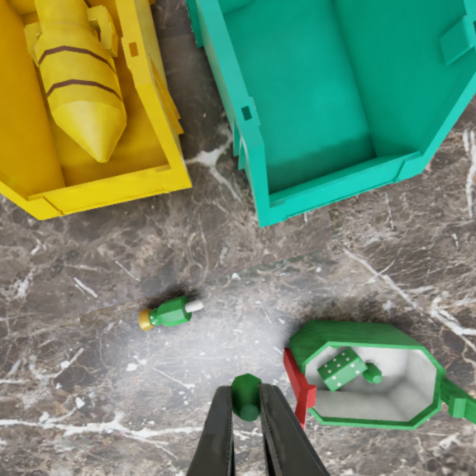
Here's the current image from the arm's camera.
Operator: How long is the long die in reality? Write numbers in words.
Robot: four centimetres
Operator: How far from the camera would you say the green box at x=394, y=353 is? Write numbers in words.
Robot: eighteen centimetres
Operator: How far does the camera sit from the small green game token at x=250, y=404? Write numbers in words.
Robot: eight centimetres
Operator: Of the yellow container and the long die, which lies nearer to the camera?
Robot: the yellow container
